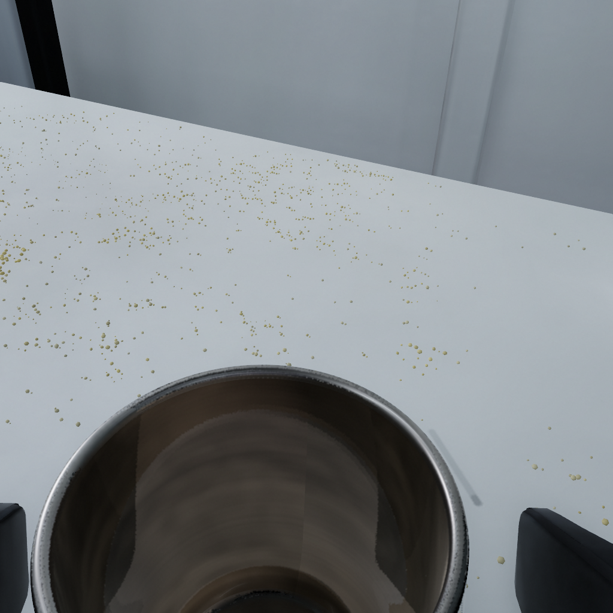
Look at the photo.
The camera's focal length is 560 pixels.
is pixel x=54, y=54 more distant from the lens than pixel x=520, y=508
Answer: Yes.
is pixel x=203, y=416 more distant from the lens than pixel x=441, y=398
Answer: No.
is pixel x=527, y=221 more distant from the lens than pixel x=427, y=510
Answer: Yes.
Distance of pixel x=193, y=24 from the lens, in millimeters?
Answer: 956 mm.
